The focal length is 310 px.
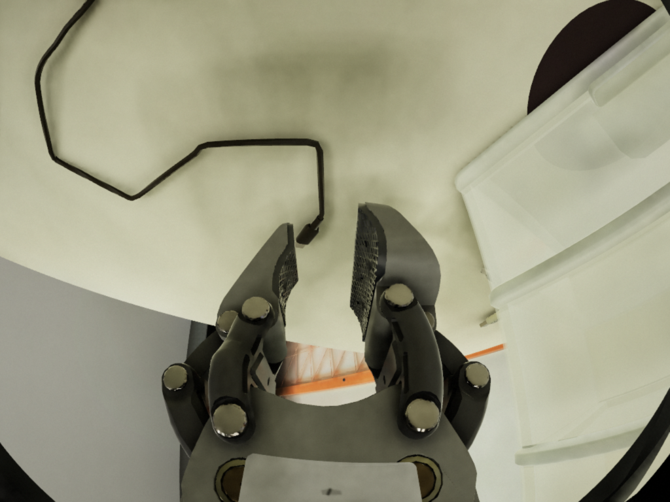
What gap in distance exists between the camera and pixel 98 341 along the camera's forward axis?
1065mm

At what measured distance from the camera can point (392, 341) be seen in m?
0.08

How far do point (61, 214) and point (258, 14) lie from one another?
7.43 inches

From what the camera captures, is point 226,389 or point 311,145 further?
point 311,145

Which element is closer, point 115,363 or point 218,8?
point 218,8

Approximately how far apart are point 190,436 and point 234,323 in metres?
0.03

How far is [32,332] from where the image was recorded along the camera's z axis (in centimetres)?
87.5

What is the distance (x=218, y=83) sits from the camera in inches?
4.06

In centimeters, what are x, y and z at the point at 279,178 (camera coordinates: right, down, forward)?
(-2.7, -3.6, 15.0)

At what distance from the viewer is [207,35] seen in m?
0.09

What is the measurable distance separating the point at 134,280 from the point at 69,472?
1335 mm

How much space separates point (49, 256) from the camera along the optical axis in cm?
20.4

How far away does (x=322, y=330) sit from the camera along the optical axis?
0.36 meters

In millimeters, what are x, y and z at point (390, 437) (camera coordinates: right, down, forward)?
(13, 43, 63)

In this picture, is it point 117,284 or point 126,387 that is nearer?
point 117,284

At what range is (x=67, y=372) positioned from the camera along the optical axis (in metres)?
0.91

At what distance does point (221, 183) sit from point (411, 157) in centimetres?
9.5
